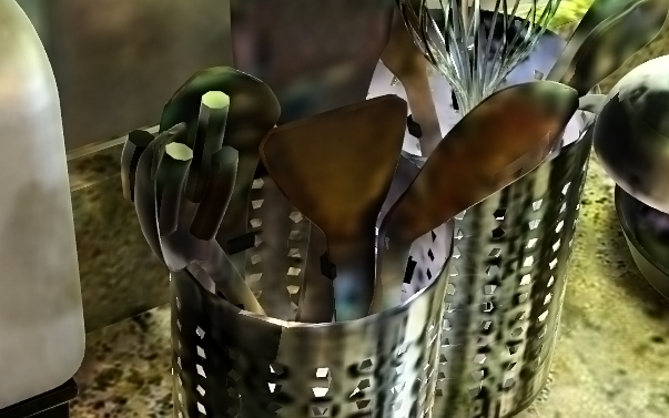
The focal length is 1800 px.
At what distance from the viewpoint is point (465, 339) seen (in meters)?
0.856

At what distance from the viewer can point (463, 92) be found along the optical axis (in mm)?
799

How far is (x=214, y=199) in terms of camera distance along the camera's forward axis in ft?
2.111

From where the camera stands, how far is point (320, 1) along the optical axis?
2.414ft

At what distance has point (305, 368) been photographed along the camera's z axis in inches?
28.48

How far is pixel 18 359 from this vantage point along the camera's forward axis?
0.732 m

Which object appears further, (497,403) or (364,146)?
(497,403)

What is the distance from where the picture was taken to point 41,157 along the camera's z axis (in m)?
0.682

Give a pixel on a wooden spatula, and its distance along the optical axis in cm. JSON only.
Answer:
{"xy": [308, 167], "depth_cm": 73.4}

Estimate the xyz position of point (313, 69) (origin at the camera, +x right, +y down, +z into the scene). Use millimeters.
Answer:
(-9, -59, 754)

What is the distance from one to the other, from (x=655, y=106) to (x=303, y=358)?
175mm

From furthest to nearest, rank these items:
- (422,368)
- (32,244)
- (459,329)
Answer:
(459,329) > (422,368) > (32,244)

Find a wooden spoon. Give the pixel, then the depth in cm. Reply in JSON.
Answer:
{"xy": [473, 169], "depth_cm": 74.9}

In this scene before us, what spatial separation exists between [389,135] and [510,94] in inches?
2.06

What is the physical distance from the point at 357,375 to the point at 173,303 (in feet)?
0.285

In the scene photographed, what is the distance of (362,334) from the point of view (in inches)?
28.13

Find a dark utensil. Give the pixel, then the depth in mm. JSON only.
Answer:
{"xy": [604, 54], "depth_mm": 808}

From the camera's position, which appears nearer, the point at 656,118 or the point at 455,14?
the point at 656,118

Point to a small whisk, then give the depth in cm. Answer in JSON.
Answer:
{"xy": [490, 88], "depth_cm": 78.9}

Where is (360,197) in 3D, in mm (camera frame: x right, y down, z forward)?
(11, -5, 752)

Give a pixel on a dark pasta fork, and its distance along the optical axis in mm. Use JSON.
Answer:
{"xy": [169, 202], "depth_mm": 607}

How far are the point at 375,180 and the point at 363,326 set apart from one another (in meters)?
0.070
